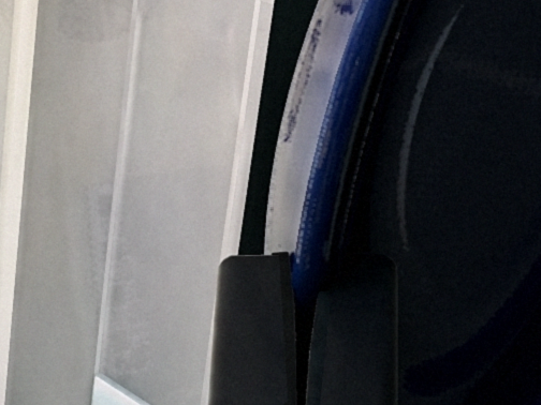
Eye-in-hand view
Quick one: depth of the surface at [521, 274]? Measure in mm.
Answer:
~199 mm
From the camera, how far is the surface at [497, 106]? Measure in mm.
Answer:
~177 mm
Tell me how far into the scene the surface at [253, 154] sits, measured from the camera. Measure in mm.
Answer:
~260 mm
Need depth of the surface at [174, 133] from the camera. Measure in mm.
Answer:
~769 mm
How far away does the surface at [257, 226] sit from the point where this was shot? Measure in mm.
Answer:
~263 mm
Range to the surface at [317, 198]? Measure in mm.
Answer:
~116 mm
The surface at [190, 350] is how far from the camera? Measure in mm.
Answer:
~791 mm
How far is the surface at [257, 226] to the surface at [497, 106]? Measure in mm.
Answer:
~95 mm
